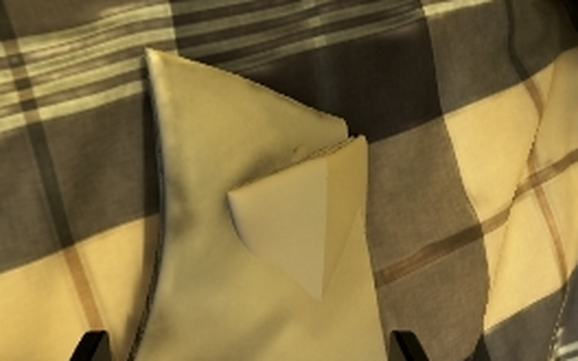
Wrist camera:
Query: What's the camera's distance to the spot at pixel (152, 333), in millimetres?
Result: 230 mm
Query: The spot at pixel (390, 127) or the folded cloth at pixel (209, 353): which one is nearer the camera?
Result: the folded cloth at pixel (209, 353)
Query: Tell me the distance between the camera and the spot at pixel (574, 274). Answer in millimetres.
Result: 406 mm
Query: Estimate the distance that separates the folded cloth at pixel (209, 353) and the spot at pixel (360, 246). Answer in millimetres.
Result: 104 mm
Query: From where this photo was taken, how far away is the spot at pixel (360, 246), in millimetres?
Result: 297 mm
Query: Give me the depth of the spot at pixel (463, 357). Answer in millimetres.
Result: 343 mm
